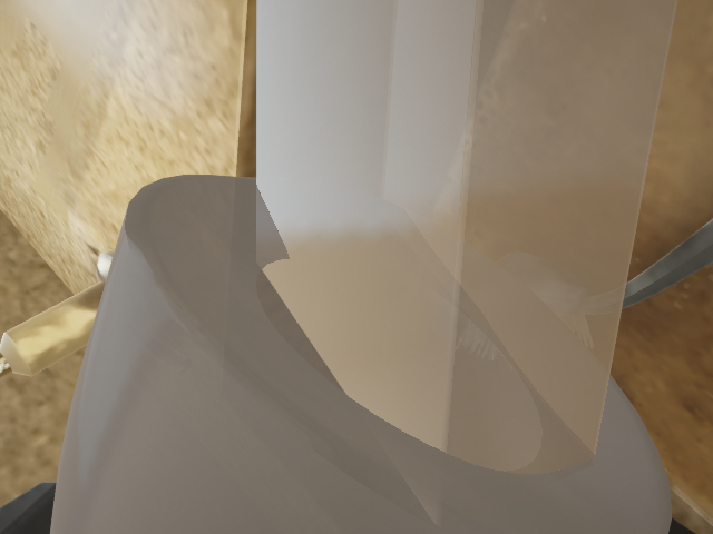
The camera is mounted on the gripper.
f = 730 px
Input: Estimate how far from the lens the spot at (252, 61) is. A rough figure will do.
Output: The camera sees the spot at (252, 61) at a depth of 0.21 meters.
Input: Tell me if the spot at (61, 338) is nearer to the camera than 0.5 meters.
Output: yep
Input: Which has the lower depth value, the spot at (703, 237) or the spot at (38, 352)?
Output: Of the spot at (703, 237) and the spot at (38, 352), the one in front from the camera's view is the spot at (703, 237).
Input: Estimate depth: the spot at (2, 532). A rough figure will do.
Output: Looking through the camera, the spot at (2, 532) is about 0.09 meters away.
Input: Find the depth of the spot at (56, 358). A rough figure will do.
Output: The spot at (56, 358) is at a depth of 0.34 meters.
